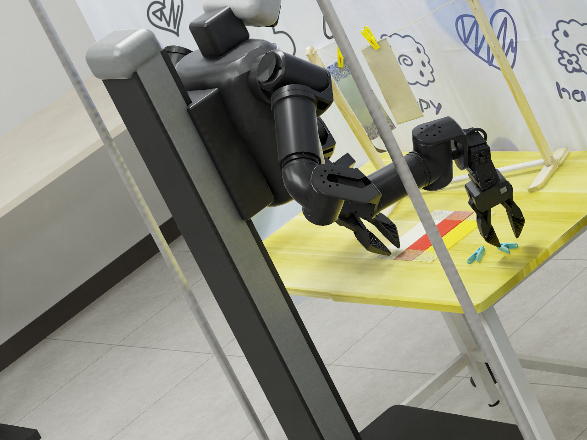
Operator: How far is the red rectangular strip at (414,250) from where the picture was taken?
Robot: 4.50 m
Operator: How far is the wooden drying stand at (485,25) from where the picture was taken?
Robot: 4.46 m
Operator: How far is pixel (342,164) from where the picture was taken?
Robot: 4.43 m
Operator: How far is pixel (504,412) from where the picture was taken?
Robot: 5.29 m
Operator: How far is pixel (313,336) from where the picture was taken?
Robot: 6.30 m
